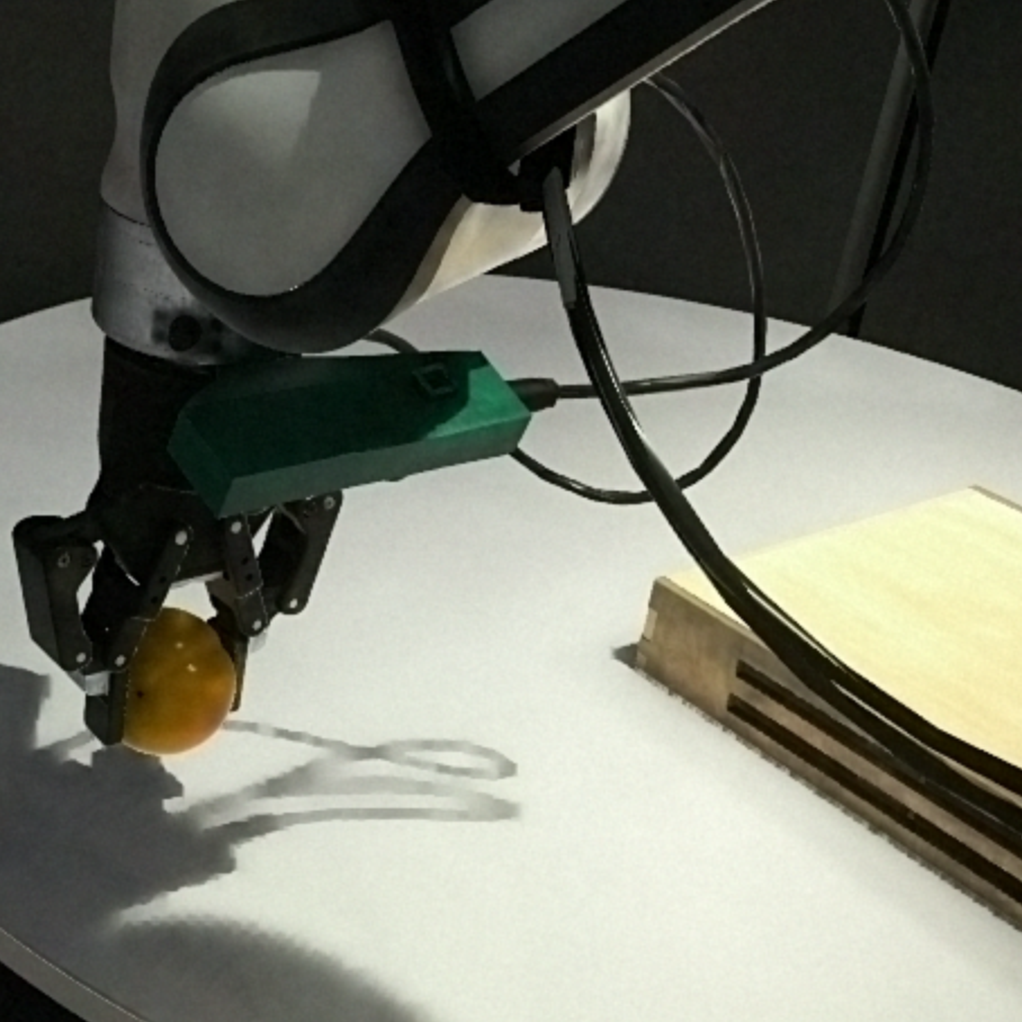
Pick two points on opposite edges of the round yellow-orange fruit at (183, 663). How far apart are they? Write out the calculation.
Real span ≈ 5.8 cm
Opposite edges: (175, 753), (188, 612)
Span in the image = √((188 − 175)² + (753 − 612)²) = 142 px
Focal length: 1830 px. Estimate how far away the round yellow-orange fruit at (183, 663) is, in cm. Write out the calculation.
Depth = focal length × real span / span in the image = 1830 × 5.8 / 142 = 74.7 cm
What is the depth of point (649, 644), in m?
0.958
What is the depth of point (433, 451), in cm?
63.6
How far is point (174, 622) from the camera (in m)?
0.741
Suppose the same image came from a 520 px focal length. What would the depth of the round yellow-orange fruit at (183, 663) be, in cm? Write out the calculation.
Depth = focal length × real span / span in the image = 520 × 5.8 / 142 = 21.2 cm
